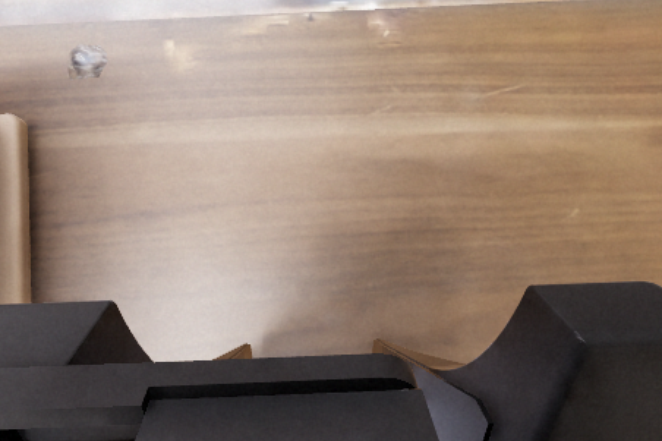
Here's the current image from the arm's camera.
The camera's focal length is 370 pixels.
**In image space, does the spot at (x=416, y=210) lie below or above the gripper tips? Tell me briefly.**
The spot at (x=416, y=210) appears above the gripper tips in the image.

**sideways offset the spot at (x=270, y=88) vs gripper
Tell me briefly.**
Close to 0.8 inches to the left.

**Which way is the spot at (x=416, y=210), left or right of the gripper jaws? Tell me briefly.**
From what I can see, right.

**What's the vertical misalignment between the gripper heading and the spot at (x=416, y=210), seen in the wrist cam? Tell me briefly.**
1.5 inches up in the tool frame.

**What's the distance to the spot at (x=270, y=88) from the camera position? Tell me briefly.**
Roughly 7.8 inches.

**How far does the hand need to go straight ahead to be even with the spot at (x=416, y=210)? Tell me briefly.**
Close to 1.9 inches.

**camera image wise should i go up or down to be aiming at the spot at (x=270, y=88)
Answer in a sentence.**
Shift up, then it points at the spot at (x=270, y=88).

